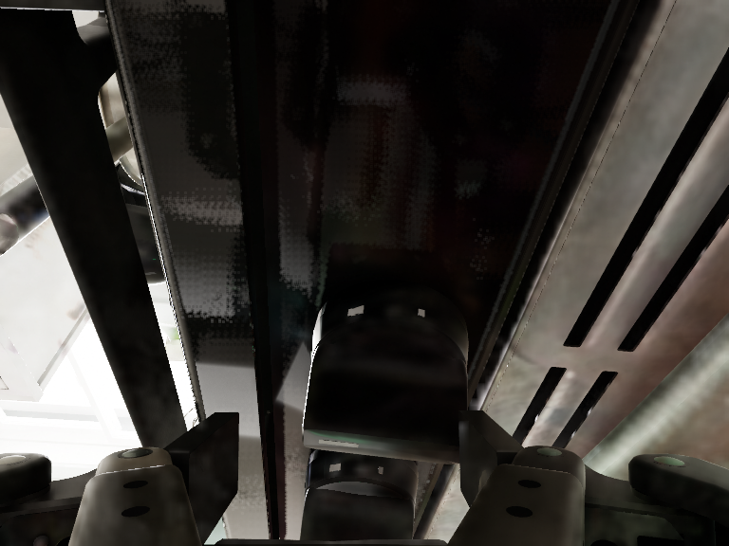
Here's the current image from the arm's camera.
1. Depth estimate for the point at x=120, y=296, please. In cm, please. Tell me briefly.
Roughly 16.5 cm.
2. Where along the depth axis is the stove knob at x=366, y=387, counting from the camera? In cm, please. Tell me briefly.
13.7 cm.
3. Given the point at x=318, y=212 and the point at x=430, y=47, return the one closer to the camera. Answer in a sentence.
It looks like the point at x=430, y=47 is nearer.
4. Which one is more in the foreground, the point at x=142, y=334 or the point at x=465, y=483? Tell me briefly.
The point at x=465, y=483, I think.
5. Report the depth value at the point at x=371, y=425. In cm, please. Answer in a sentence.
The point at x=371, y=425 sits about 12.9 cm away.
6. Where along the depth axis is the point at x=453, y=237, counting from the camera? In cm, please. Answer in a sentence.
Its depth is about 13.6 cm.
